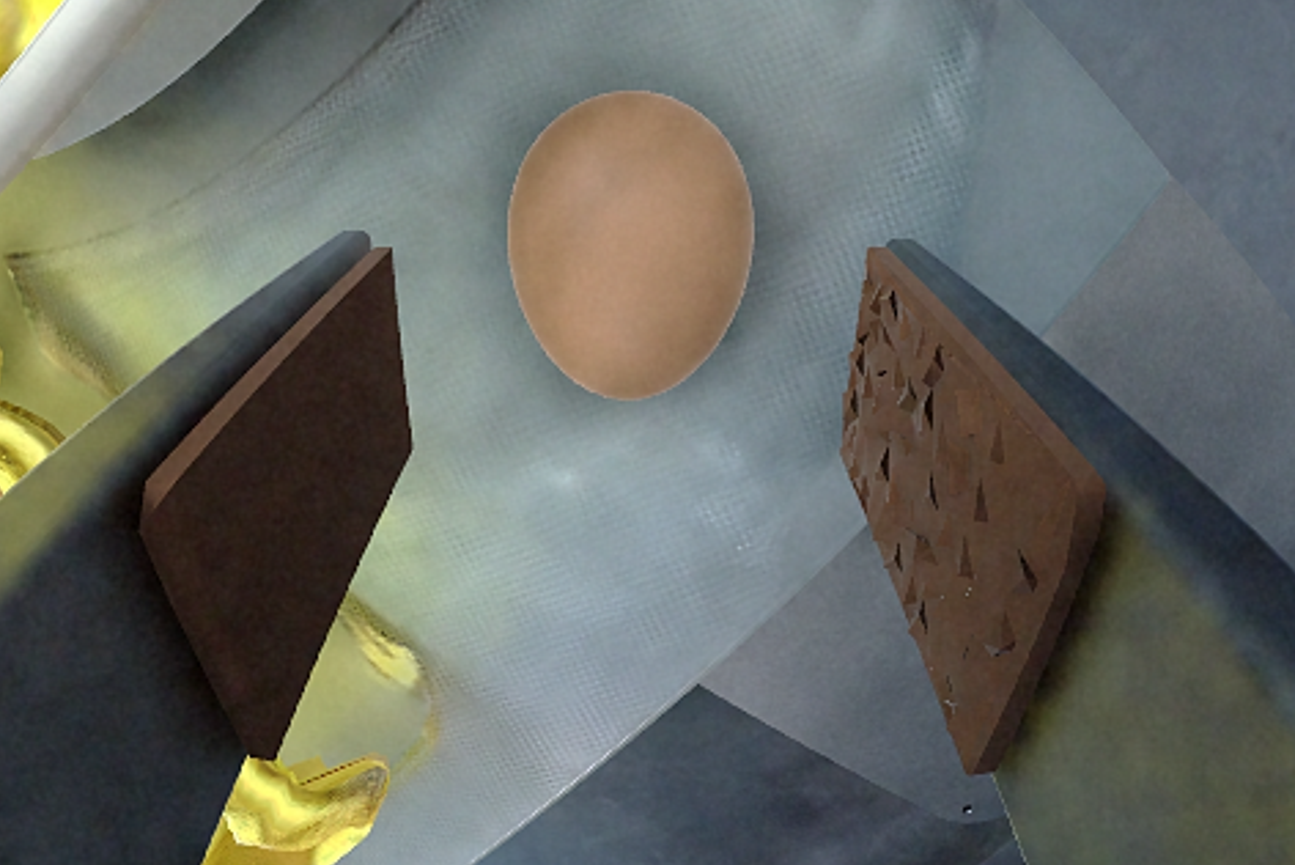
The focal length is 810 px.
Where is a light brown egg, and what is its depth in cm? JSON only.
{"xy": [635, 210], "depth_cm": 11.6}
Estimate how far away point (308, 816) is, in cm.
11.7
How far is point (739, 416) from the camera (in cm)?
16.5
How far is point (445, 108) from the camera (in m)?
0.153
